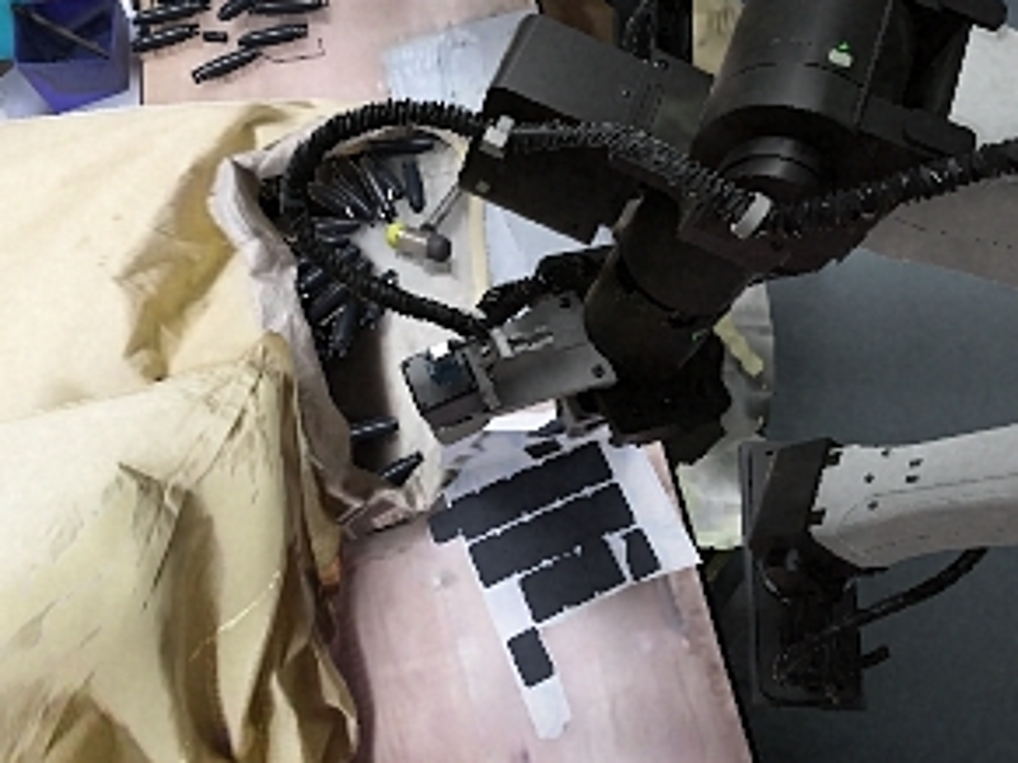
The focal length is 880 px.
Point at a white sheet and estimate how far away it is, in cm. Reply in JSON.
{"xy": [568, 509], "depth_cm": 70.8}
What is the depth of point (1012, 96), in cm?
25.6
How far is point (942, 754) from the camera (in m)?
1.214
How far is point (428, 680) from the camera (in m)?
0.672
